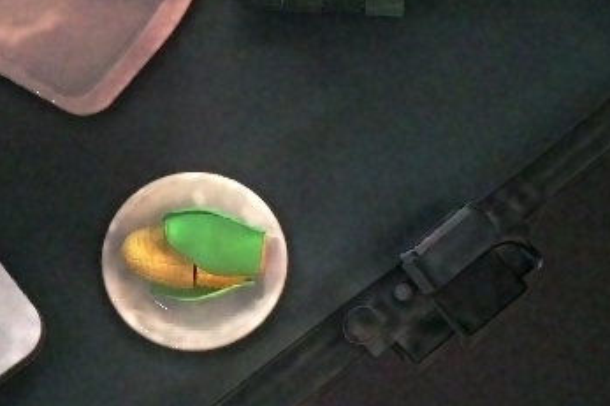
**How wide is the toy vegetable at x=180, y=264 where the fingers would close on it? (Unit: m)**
0.05

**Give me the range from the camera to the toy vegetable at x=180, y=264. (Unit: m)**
2.19

